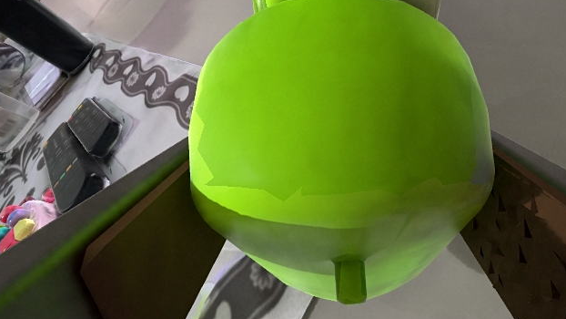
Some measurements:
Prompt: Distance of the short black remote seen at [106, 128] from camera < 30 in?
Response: yes

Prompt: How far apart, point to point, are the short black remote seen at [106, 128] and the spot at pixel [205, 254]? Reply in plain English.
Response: About 14.9 in apart.

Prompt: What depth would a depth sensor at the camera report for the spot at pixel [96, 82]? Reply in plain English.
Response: 21.7 in, roughly.

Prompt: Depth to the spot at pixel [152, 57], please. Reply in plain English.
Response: Roughly 18.5 in from the viewpoint.

